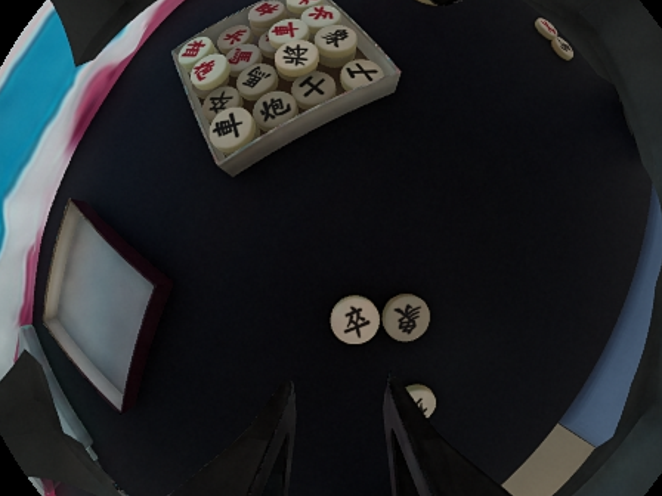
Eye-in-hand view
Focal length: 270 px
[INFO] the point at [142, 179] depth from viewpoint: 15.5 cm
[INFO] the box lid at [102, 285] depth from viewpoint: 15.2 cm
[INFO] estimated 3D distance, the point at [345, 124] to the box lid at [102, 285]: 21.1 cm
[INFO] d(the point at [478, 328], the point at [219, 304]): 16.1 cm
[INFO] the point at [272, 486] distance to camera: 6.4 cm
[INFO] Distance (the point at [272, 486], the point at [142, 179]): 19.5 cm
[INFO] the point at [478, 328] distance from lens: 14.5 cm
